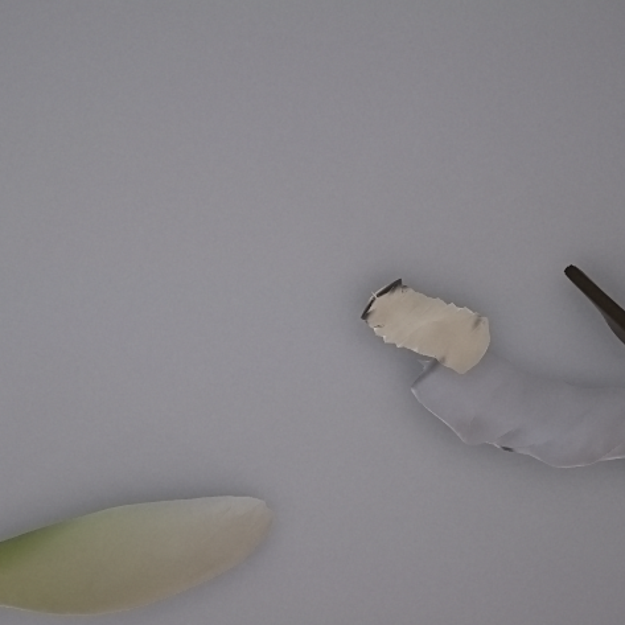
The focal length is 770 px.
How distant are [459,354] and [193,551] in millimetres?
104

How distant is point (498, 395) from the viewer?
225mm

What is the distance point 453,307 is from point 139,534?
0.12m

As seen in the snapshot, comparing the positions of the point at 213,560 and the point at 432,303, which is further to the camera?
the point at 213,560

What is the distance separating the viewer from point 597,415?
0.720 ft

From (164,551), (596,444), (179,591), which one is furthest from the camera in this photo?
(179,591)

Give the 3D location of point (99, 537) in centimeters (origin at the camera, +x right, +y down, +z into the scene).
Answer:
(-6.9, 7.3, 24.2)

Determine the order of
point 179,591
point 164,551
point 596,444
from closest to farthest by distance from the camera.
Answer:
point 596,444
point 164,551
point 179,591

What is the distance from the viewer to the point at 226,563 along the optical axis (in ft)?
0.83

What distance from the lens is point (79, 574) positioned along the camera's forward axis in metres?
0.24

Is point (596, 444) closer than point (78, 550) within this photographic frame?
Yes

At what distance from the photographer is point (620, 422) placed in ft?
0.73

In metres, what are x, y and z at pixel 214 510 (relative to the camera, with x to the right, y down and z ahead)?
(-0.032, 0.065, 0.247)

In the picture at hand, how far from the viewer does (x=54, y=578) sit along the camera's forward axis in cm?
24.0

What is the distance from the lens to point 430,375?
0.22m

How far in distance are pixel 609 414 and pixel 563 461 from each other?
1.8cm

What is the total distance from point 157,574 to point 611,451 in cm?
14.3

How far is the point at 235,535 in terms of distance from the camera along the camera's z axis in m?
0.25

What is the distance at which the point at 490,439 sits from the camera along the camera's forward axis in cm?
22.3

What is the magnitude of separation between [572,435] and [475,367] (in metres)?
0.03

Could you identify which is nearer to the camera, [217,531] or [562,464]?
[562,464]

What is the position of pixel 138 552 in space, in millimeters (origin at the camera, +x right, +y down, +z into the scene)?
(-56, 77, 238)

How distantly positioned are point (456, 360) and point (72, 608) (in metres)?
0.15
